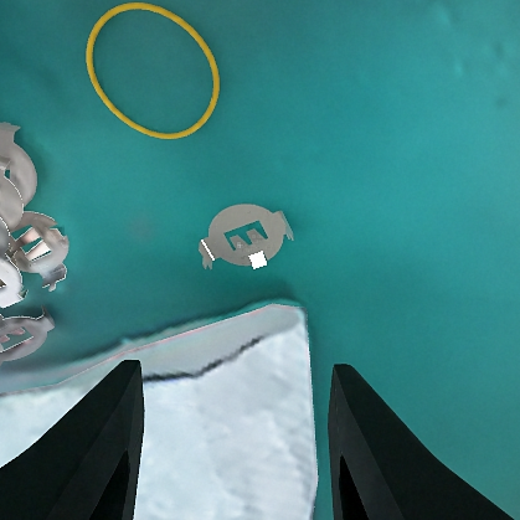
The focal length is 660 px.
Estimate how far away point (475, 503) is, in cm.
6.8
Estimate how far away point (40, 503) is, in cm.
6.7
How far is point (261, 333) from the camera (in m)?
0.159
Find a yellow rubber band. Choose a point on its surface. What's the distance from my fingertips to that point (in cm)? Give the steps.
Where the fingertips would meet: pixel (236, 389), depth: about 11.5 cm
Yellow rubber band: pixel (216, 77), depth: about 13.4 cm
Forward = object depth - fingertip depth = 13.4 - 11.5 = 1.9 cm
Right of the fingertips: about -0.4 cm
Down from the fingertips: about -5.8 cm
Distance = sqrt(forward^2 + right^2 + down^2) = sqrt(1.9^2 + (-0.4)^2 + (-5.8)^2) = 6.1 cm
